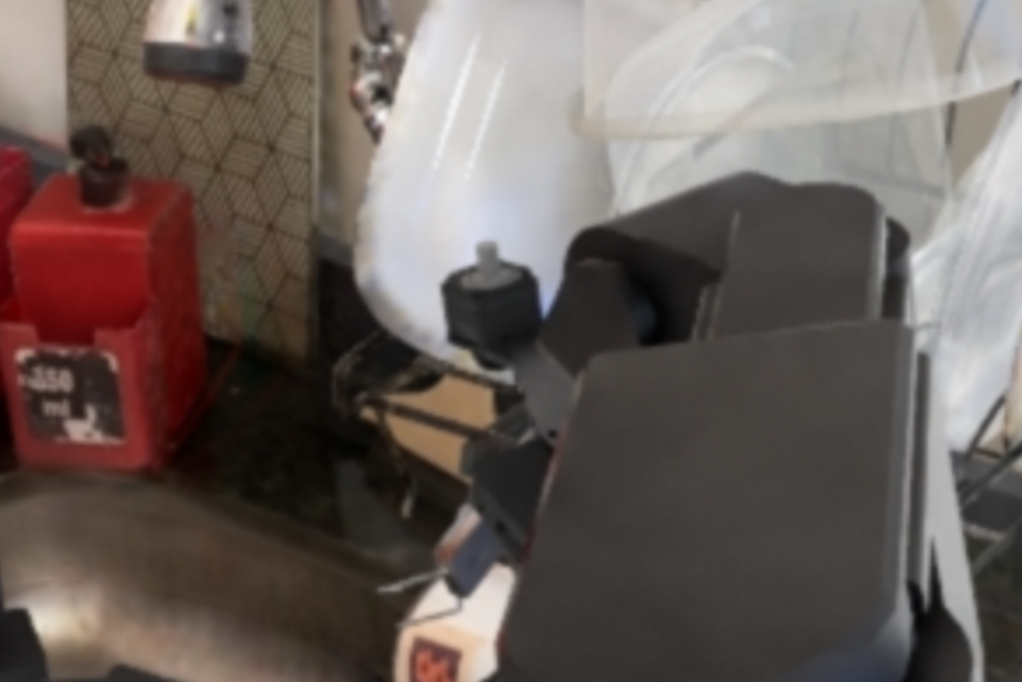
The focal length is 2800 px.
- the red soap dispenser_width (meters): 0.11
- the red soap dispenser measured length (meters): 0.19
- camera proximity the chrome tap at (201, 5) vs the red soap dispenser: chrome tap
